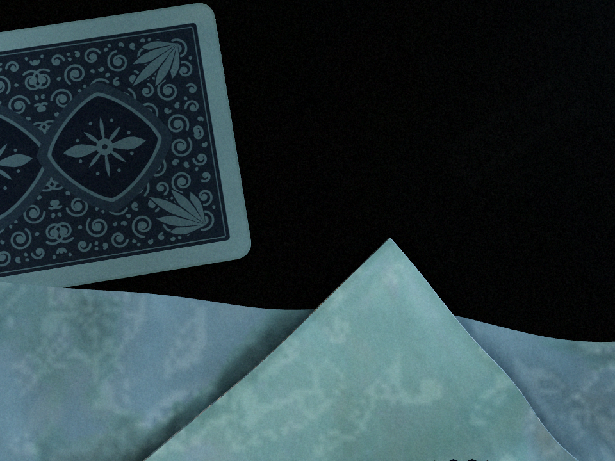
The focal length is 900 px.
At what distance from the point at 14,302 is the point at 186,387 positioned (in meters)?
0.044

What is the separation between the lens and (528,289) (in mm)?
215

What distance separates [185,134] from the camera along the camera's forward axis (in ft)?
0.705

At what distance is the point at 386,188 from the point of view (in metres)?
0.216

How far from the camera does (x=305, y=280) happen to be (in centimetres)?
21.4

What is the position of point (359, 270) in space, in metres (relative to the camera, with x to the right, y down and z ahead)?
(0.012, 0.009, 0.206)

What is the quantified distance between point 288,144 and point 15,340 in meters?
0.078

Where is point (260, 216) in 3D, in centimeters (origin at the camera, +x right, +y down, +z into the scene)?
(-1.1, -0.3, 21.5)

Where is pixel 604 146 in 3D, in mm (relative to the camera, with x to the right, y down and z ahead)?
(73, -20, 218)

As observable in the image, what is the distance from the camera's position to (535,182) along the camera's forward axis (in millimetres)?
217

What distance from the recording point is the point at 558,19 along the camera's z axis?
0.221 meters

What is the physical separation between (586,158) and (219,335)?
0.099 meters

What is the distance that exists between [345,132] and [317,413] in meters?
0.067

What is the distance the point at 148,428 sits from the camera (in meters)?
0.208

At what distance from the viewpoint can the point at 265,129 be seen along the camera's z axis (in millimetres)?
217

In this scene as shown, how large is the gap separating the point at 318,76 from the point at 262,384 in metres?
0.075

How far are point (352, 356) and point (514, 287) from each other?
0.143ft

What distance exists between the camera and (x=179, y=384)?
210mm
